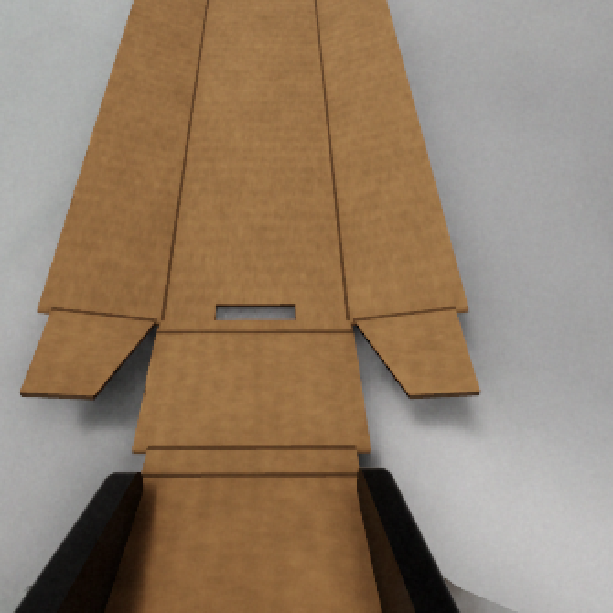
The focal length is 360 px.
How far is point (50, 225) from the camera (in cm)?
11.9
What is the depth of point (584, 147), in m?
0.14
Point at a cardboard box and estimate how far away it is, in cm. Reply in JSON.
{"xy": [262, 200], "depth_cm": 12.1}
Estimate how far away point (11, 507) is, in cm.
8.4
